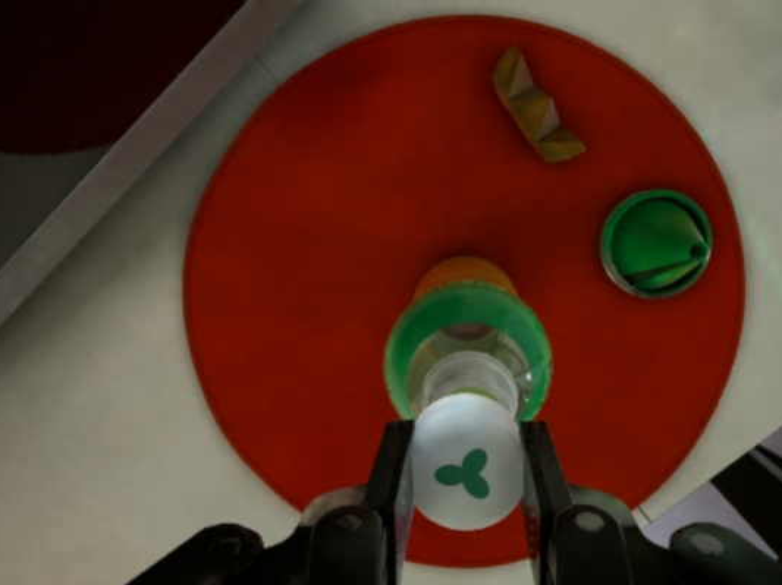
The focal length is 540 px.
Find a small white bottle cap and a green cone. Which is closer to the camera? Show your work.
Small white bottle cap: at (483, 461), depth ≈ 13.0 cm
Green cone: at (646, 251), depth ≈ 32.1 cm
Compare the depths: 13.0 < 32.1
Closer to the camera: small white bottle cap
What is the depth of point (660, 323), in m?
0.367
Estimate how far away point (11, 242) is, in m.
0.285
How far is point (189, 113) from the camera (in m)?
0.315
